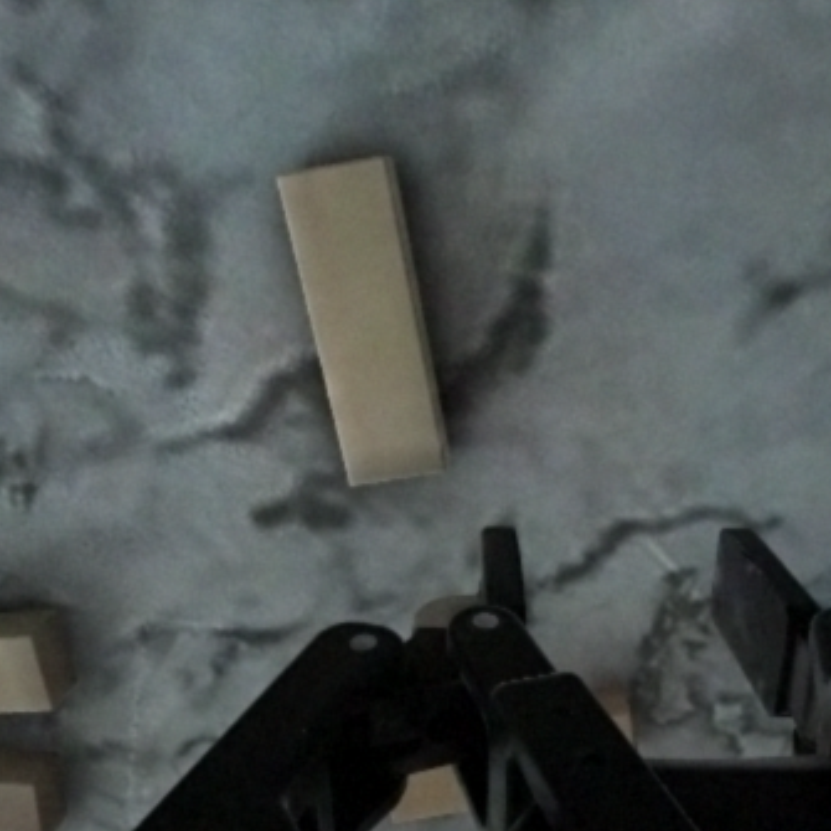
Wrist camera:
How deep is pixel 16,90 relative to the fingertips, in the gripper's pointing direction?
Estimated 5.0 centimetres.
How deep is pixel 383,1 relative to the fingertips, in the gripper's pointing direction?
Estimated 4.6 centimetres.
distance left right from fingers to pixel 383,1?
Just about 5.0 centimetres left.
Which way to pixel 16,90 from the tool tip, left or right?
Hmm, left.
